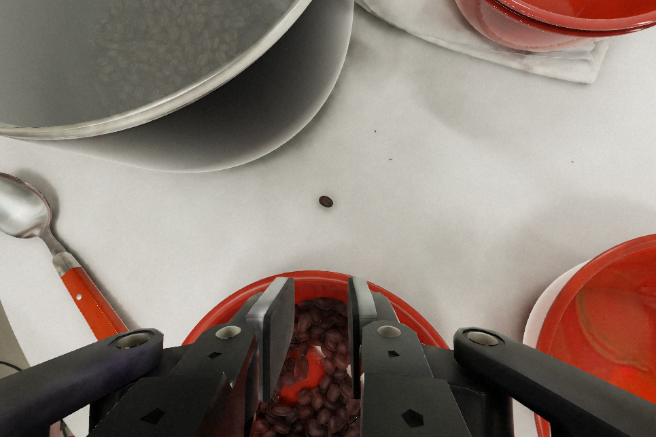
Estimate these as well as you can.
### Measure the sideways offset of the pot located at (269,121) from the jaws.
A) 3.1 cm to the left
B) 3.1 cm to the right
A)

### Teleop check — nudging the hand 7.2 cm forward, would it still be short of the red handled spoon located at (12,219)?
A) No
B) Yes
B)

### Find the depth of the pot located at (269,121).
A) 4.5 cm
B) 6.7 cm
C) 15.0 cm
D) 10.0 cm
C)

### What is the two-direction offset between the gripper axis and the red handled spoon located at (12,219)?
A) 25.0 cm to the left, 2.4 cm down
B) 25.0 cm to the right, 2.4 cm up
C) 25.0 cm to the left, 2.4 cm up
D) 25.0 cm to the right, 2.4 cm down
C)

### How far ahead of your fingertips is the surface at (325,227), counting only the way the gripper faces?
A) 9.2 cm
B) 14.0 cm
A)

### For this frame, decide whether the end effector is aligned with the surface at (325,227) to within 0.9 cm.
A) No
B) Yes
A)

